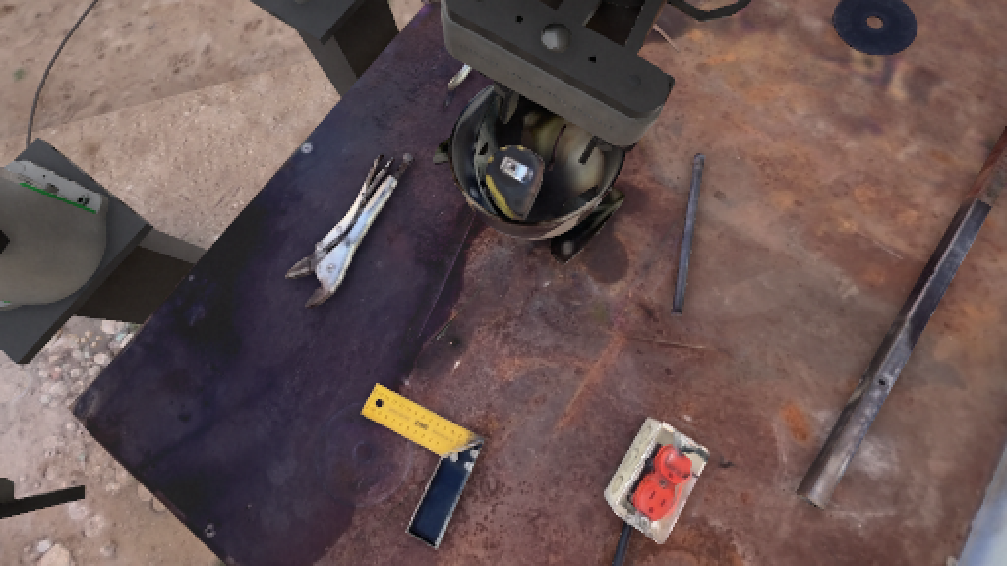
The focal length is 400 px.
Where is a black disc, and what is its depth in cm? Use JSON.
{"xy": [854, 10], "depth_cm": 56.7}
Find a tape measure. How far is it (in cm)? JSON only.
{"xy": [516, 195], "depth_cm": 45.5}
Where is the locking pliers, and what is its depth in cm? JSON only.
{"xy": [355, 230], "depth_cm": 51.1}
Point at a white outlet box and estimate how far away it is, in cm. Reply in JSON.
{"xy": [655, 486], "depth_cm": 39.3}
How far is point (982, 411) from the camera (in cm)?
44.2
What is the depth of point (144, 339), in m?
0.51
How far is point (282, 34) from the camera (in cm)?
163.7
